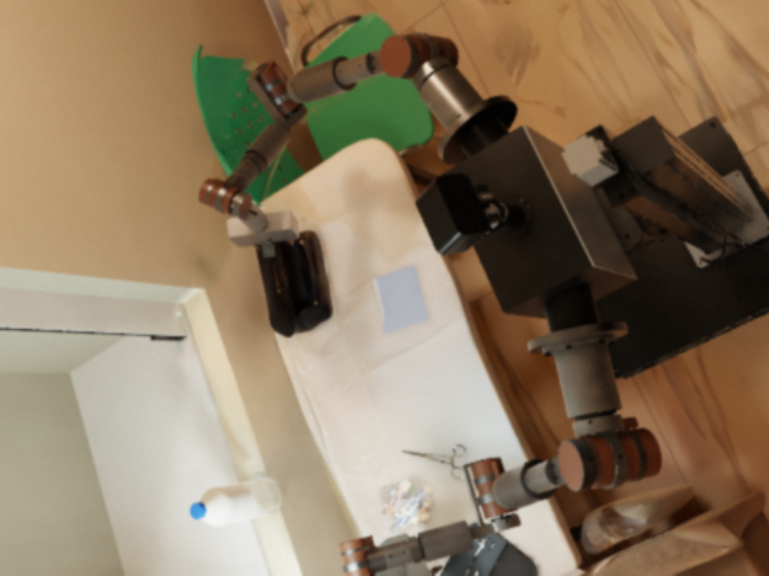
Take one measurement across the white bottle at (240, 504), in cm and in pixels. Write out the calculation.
Actual span ≈ 7.8 cm
Edges: (236, 483), (243, 520)
Span in the image = √((243 − 236)² + (520 − 483)²) = 38 px
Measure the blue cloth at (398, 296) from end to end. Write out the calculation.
Actual span ≈ 13.8 cm
Edges: (393, 272), (406, 327)
Span in the image = √((406 − 393)² + (327 − 272)²) = 57 px
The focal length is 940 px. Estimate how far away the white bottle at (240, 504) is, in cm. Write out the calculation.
Distance = focal length × actual span ÷ span in the image = 940 × 7.8 ÷ 38 = 192.9 cm
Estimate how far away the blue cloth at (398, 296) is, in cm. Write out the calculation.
Distance = focal length × actual span ÷ span in the image = 940 × 13.8 ÷ 57 = 227.6 cm
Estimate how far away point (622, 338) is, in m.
2.348
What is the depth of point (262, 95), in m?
2.079
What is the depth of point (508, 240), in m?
1.661
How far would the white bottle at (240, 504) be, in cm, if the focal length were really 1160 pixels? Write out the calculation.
Distance = focal length × actual span ÷ span in the image = 1160 × 7.8 ÷ 38 = 238.1 cm
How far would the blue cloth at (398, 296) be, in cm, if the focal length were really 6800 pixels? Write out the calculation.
Distance = focal length × actual span ÷ span in the image = 6800 × 13.8 ÷ 57 = 1646.3 cm
